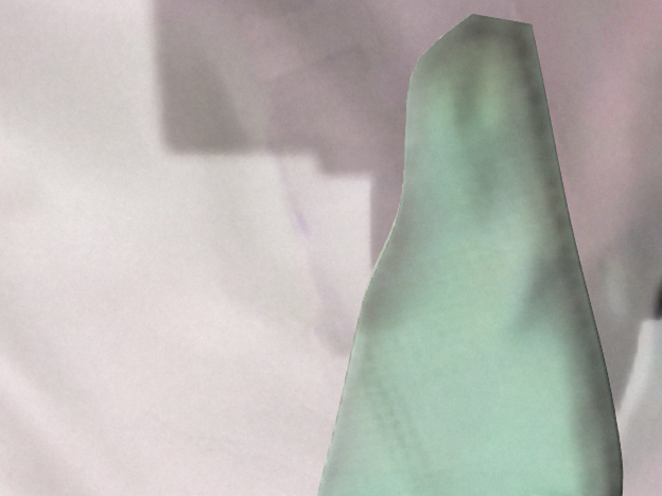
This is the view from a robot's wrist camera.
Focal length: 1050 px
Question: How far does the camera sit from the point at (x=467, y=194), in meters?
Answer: The point at (x=467, y=194) is at a depth of 0.114m.

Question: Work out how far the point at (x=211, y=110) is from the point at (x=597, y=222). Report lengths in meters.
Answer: The distance from the point at (x=211, y=110) to the point at (x=597, y=222) is 0.068m.

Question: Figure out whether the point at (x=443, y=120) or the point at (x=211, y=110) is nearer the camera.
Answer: Looking at the point at (x=211, y=110) and the point at (x=443, y=120), what sits nearer the lens is the point at (x=443, y=120).

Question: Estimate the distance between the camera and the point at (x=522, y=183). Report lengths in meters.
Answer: From the lens, the point at (x=522, y=183) is about 0.113m away.

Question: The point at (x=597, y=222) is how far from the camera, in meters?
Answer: From the lens, the point at (x=597, y=222) is about 0.180m away.

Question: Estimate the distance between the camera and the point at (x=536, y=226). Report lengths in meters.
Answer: Along the camera's viewing axis, the point at (x=536, y=226) is 0.114m out.

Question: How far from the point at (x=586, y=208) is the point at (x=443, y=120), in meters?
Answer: The point at (x=443, y=120) and the point at (x=586, y=208) sit about 0.075m from each other.

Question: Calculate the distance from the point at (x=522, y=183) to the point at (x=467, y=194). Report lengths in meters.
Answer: The distance of the point at (x=522, y=183) from the point at (x=467, y=194) is about 0.006m.

